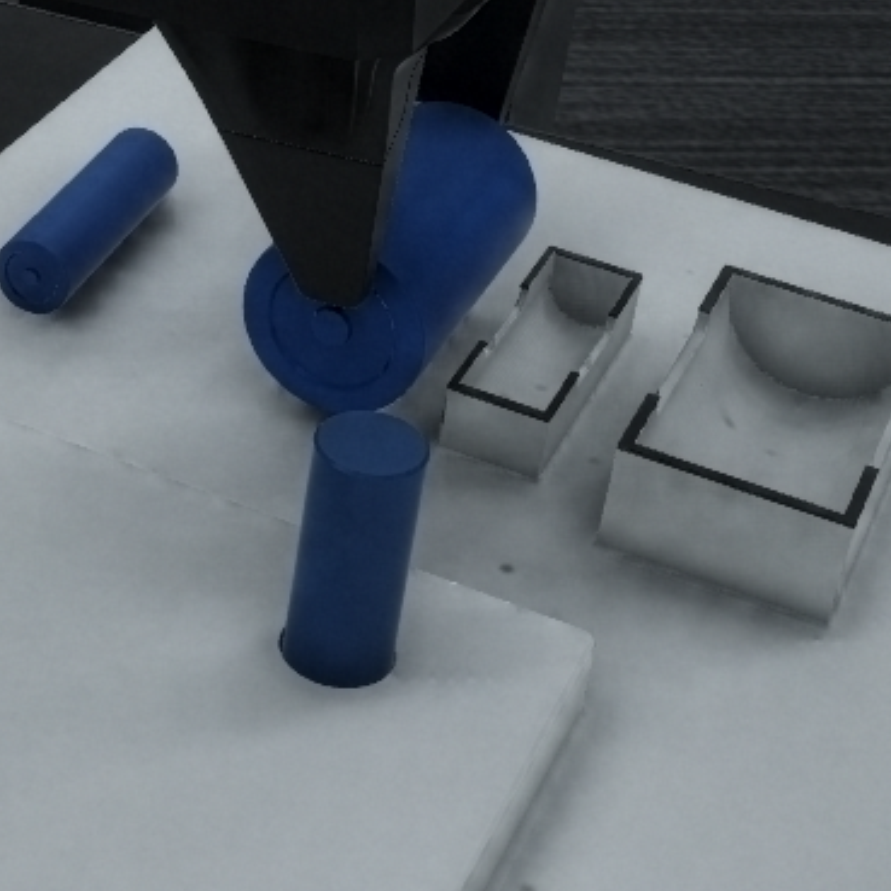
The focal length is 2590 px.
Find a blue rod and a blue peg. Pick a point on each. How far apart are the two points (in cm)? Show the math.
Blue rod: pixel (134, 187), depth: about 48.1 cm
Blue peg: pixel (387, 462), depth: about 34.9 cm
Gap across the image: about 5.2 cm
Depth gap = 48.1 - 34.9 = 13.2 cm
Total distance = sqrt(gap across the image^2 + depth gap^2) = sqrt(5.2^2 + 13.2^2) = 14.2 cm
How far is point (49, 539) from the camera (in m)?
0.39
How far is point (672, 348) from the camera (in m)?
0.47
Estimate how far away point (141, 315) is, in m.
0.47
